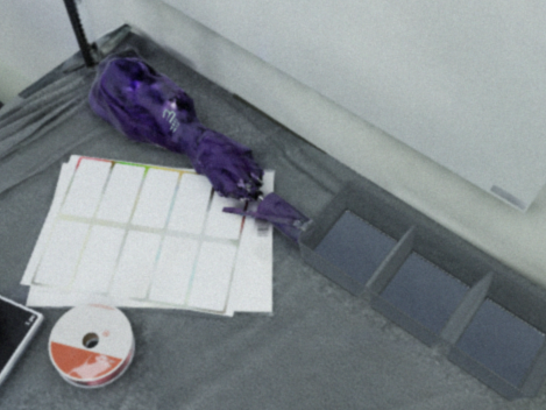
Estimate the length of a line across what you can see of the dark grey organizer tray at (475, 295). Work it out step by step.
Physical size: about 12.8 cm
Edge pixels: (408, 331), (460, 247)
Size in the image = sqrt((460 - 408)^2 + (331 - 247)^2) = 99 px
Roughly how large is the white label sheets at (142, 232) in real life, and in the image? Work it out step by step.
Physical size: about 28.2 cm
Edge pixels: (46, 218), (249, 249)
Size in the image = sqrt((249 - 46)^2 + (249 - 218)^2) = 205 px
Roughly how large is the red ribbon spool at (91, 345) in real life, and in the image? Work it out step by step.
Physical size: about 9.7 cm
Edge pixels: (53, 364), (130, 326)
Size in the image = sqrt((130 - 53)^2 + (364 - 326)^2) = 86 px
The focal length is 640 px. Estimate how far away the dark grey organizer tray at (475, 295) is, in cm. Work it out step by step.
Depth = focal length * physical size / size in the image = 640 * 12.8 / 99 = 82.7 cm
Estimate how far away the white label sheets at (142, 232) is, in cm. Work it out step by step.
Depth = focal length * physical size / size in the image = 640 * 28.2 / 205 = 88.0 cm
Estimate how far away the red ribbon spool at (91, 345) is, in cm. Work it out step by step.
Depth = focal length * physical size / size in the image = 640 * 9.7 / 86 = 72.2 cm
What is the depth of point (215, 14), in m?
0.87
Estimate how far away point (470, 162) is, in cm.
74.5
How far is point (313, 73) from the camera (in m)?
0.82
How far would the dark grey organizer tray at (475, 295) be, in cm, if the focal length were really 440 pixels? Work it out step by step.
Depth = focal length * physical size / size in the image = 440 * 12.8 / 99 = 56.9 cm
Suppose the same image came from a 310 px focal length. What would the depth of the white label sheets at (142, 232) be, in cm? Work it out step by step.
Depth = focal length * physical size / size in the image = 310 * 28.2 / 205 = 42.6 cm
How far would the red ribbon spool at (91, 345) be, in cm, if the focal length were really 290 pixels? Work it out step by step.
Depth = focal length * physical size / size in the image = 290 * 9.7 / 86 = 32.7 cm
